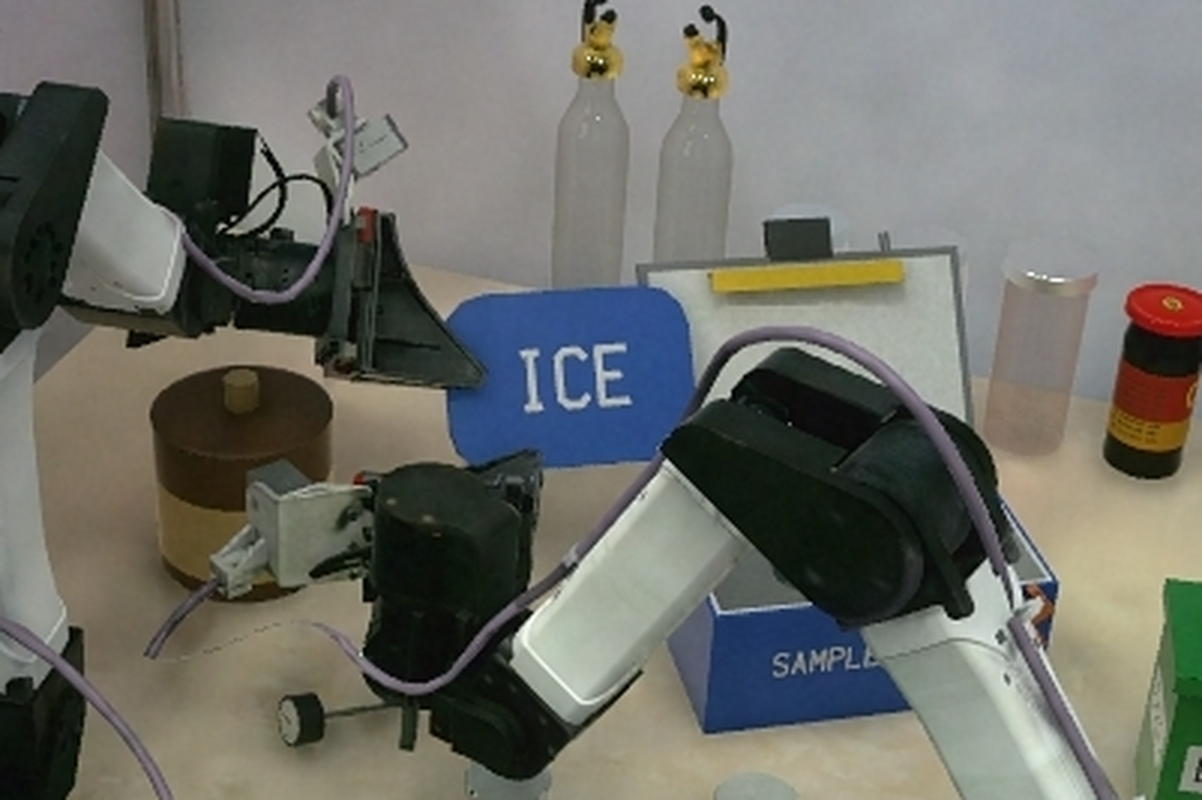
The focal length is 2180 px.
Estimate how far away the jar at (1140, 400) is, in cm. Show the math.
Physical size ~ 5.9 cm
Endpoints: (1112, 394), (1192, 412)
Size in the image = sqrt((1192 - 1112)**2 + (412 - 394)**2) = 82 px
Distance from the camera = focal length * physical size / size in the image = 2180 * 5.9 / 82 = 156.9 cm
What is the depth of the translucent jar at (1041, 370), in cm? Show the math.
Physical size ~ 6.2 cm
Endpoints: (992, 362), (1076, 377)
Size in the image = sqrt((1076 - 992)**2 + (377 - 362)**2) = 85 px
Distance from the camera = focal length * physical size / size in the image = 2180 * 6.2 / 85 = 159.0 cm
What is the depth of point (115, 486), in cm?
150.3
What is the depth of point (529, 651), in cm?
105.7
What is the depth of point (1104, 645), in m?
1.430
